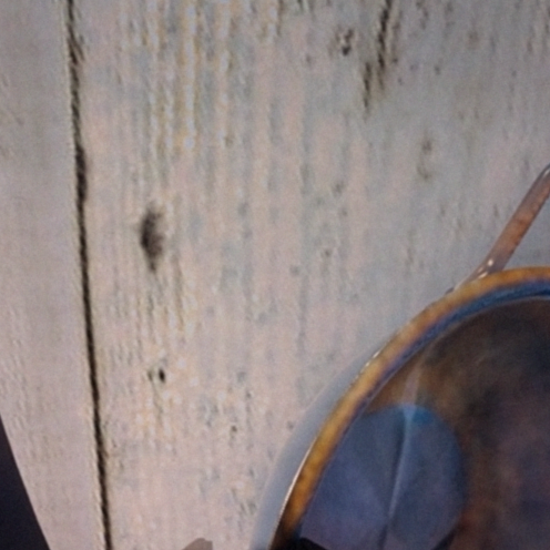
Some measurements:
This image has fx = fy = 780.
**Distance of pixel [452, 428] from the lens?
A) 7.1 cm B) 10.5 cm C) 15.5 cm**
C

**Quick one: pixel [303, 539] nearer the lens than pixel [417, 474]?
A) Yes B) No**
A

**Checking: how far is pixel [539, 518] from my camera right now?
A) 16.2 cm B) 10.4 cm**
A

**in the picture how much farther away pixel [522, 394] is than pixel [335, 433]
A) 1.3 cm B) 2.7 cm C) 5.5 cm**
C

